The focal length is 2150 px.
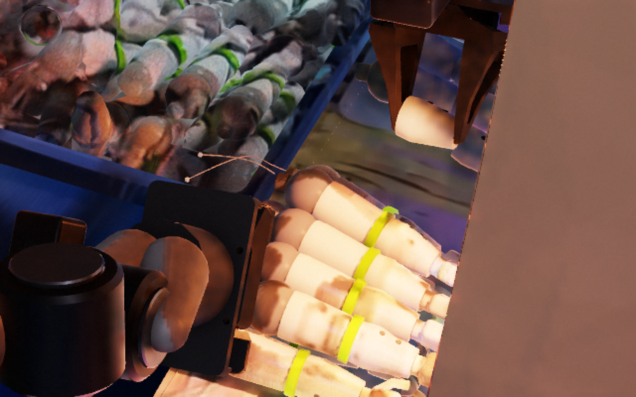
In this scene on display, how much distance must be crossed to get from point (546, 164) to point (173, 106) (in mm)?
681

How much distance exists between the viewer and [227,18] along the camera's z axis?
1.856m

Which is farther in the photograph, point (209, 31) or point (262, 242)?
point (209, 31)

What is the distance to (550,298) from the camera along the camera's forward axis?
1.096 meters

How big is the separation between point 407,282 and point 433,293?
2.0cm

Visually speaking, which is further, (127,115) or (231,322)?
(127,115)

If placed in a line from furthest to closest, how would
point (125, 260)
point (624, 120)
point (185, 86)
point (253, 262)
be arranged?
point (185, 86) → point (253, 262) → point (125, 260) → point (624, 120)

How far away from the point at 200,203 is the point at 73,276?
191mm

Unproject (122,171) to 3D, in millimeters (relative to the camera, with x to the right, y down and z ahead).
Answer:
(-152, -21, 1675)

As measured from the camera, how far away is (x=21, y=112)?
1.710 metres

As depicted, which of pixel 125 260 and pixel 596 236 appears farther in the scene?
pixel 125 260

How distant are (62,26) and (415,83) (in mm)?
290

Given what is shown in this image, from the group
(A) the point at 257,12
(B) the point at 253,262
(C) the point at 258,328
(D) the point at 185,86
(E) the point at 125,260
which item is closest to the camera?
(E) the point at 125,260

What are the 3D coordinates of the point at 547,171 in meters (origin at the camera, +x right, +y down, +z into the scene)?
(0.112, -0.013, 1.050)

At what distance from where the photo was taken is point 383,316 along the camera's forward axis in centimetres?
144.0

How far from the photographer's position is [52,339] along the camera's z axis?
1016 mm

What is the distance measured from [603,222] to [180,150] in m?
0.700

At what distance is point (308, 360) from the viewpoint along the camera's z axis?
4.678 ft

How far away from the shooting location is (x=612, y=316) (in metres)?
1.087

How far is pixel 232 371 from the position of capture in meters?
1.216

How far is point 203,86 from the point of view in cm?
169.7

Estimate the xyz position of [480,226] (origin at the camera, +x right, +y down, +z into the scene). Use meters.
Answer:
(0.082, 0.014, 1.086)

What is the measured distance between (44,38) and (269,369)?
398 mm
